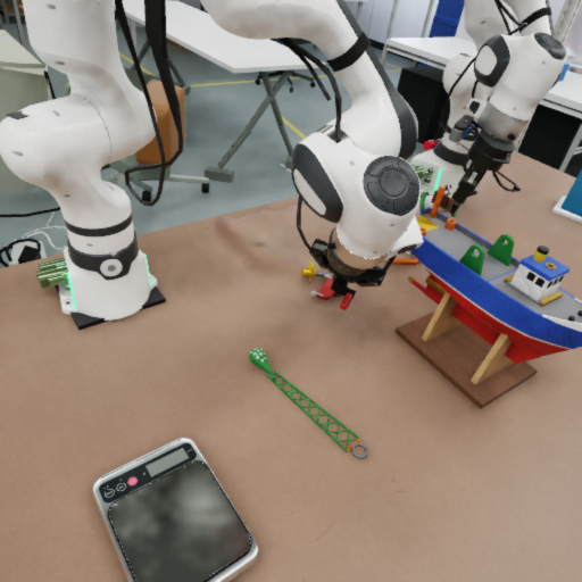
**Question:** Guess how far the green lattice strip near [262, 358] is from the lens.
A. 83.8 centimetres B. 46.6 centimetres
**Answer:** A

**Question:** whats closer to the camera the toy ship near [482, 343] or the boat superstructure near [541, 281]
A. the toy ship B. the boat superstructure
**Answer:** B

**Question:** How distant is the crank near [346, 302] from the point at [80, 26]?
A. 103.6 centimetres B. 56.2 centimetres C. 30.5 centimetres
**Answer:** B

**Question:** Please tell me the depth of the crank near [346, 302] as seen from the camera.
A. 39.8 centimetres B. 18.8 centimetres C. 177.3 centimetres D. 84.0 centimetres
**Answer:** D

**Question:** The point at [360, 398] is how far from the camera?
A. 51.7 centimetres B. 82.5 centimetres
**Answer:** B

**Question:** Kindly provide the distance between the green lattice strip near [262, 358] and the point at [213, 382].
A. 9.4 centimetres B. 3.2 centimetres C. 16.0 centimetres D. 5.5 centimetres
**Answer:** A

**Question:** How far apart are the point at [157, 570] and the boat superstructure near [541, 281] in real space, point to point?
A. 66.9 centimetres B. 31.6 centimetres
**Answer:** A

